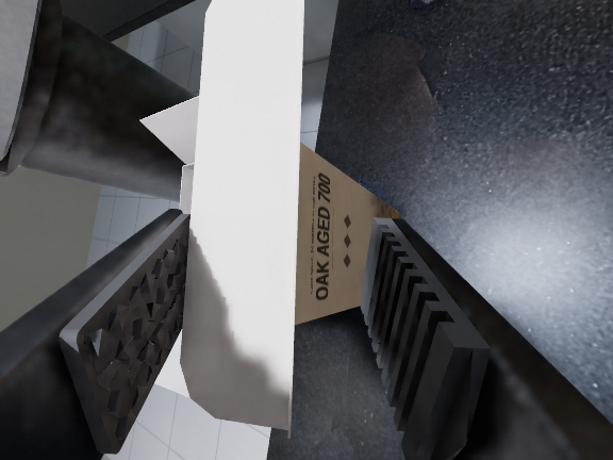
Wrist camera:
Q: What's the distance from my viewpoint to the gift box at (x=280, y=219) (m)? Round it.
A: 0.06 m
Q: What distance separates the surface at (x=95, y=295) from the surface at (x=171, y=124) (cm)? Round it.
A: 15 cm
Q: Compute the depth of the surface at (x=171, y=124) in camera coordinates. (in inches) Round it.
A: 7 in
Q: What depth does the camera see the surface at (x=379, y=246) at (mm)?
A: 62 mm
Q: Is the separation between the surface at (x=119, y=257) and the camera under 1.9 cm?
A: nope
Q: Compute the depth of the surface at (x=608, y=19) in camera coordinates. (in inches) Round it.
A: 12 in
